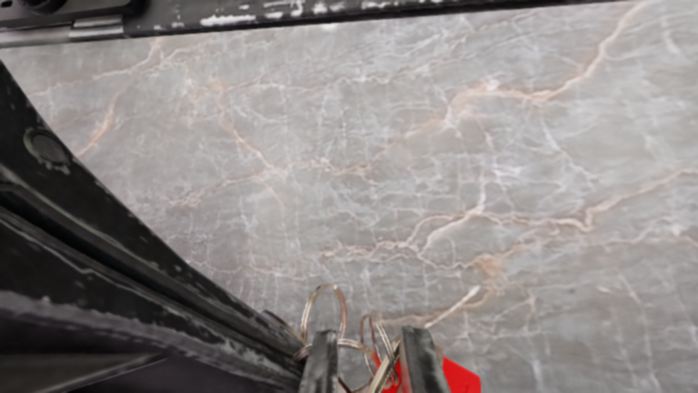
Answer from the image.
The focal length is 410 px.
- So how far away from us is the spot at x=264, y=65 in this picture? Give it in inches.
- Roughly 10.7 inches.
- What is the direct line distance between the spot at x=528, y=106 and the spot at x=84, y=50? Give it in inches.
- About 13.6 inches, straight-line.
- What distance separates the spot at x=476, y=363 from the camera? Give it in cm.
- Maybe 19.8 centimeters.
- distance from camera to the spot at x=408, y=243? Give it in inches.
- Somewhere near 8.6 inches.
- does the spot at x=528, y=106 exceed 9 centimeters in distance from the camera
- yes
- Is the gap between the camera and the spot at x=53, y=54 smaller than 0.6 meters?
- yes
